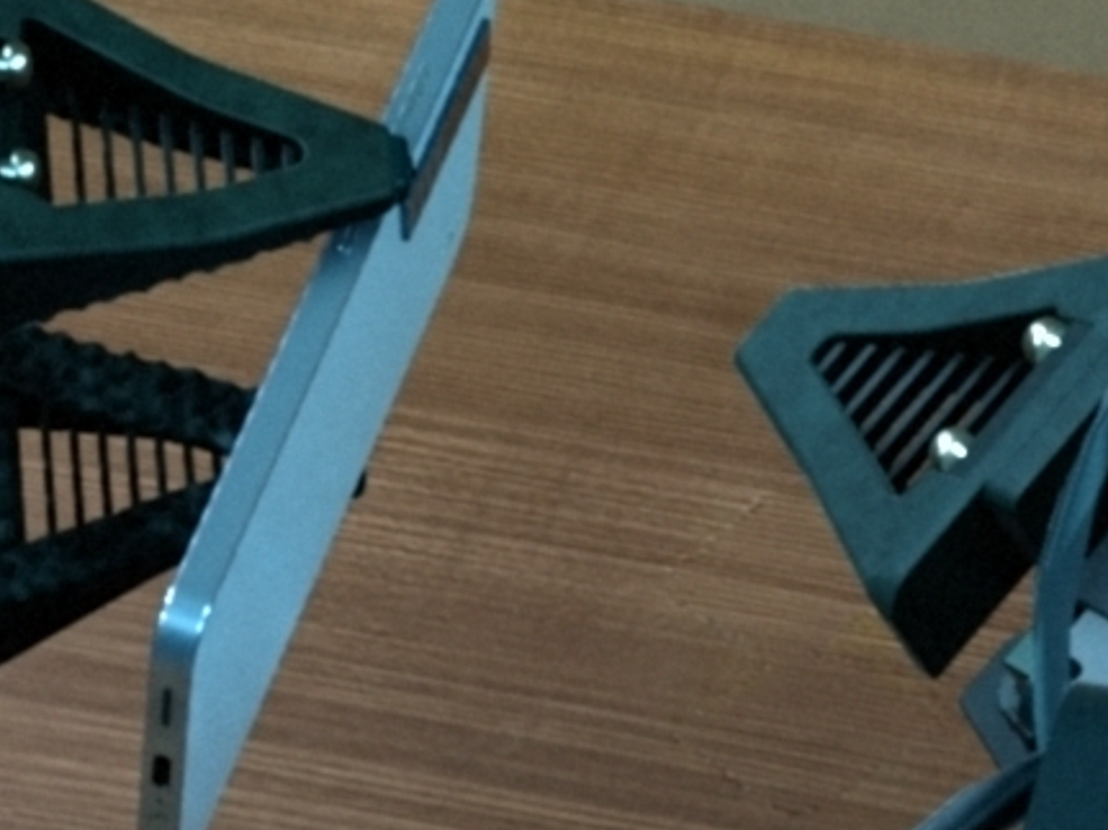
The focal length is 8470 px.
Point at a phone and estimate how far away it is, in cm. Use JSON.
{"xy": [232, 607], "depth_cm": 130.1}
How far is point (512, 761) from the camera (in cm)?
154.5
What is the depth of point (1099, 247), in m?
1.653
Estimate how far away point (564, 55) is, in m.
1.705
